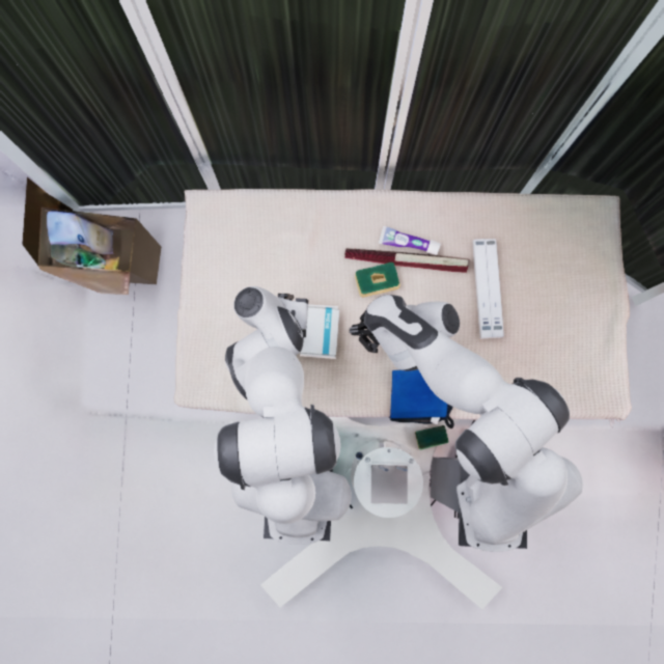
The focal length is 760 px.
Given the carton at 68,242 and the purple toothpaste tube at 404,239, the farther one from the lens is the carton.
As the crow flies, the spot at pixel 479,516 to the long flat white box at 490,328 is 0.59 meters.
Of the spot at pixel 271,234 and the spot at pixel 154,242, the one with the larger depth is the spot at pixel 154,242.
